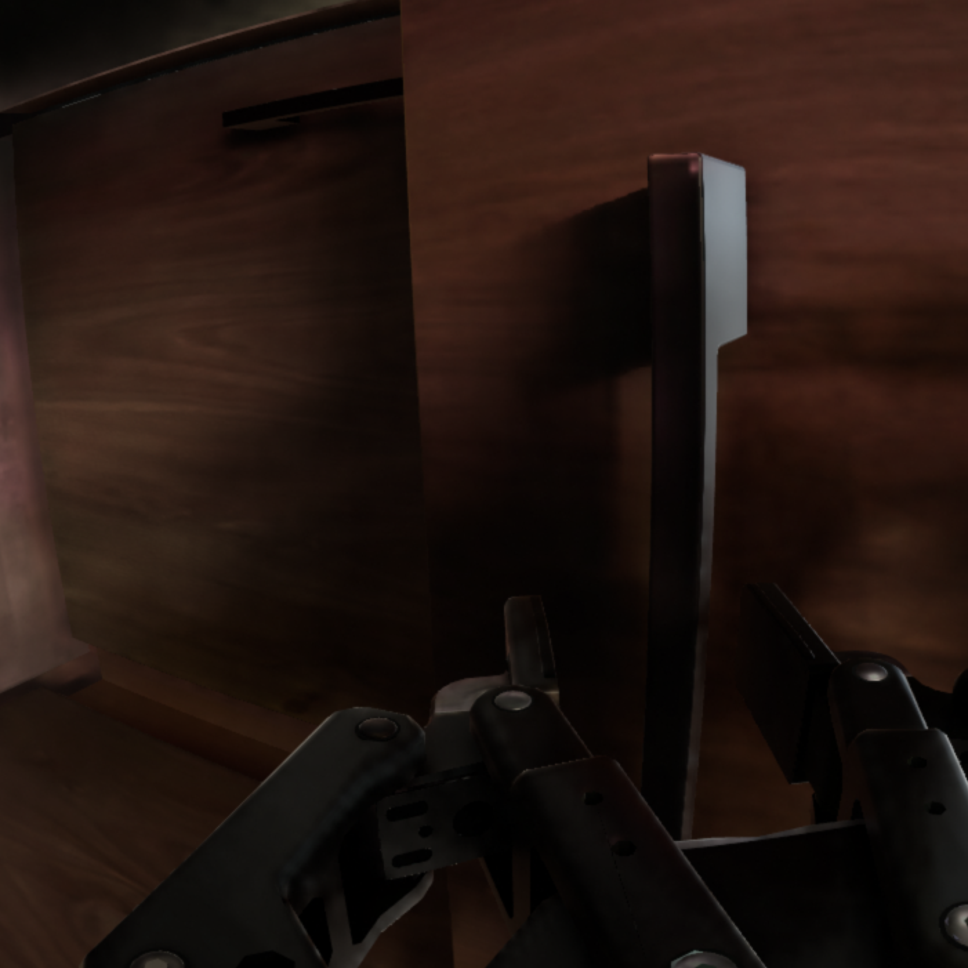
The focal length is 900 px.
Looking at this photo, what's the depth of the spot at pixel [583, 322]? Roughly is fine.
19 centimeters.
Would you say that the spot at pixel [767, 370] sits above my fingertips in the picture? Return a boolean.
True.
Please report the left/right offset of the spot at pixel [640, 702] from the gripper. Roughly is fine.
1 centimeter right.
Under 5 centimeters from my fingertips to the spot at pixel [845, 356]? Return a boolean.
False
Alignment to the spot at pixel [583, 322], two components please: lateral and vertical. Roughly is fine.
1 centimeter left, 5 centimeters up.
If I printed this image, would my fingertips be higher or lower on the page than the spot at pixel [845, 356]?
The fingertips are lower in the image.
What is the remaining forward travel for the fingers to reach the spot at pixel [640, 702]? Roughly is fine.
3 centimeters.
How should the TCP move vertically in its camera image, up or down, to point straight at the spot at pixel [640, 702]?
Down.
